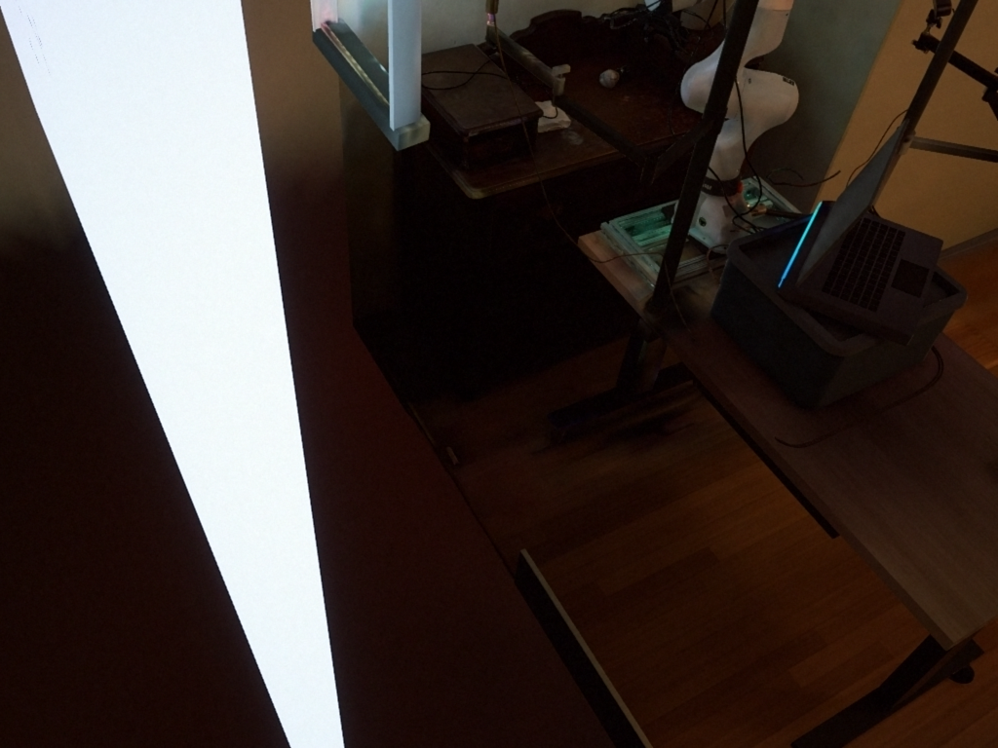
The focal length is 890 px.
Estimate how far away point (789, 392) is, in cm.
189.7
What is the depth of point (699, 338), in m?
2.005
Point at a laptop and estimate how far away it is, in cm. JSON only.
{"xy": [827, 270], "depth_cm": 183.8}
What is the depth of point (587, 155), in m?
2.405
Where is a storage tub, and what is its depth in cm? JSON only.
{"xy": [797, 376], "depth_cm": 186.0}
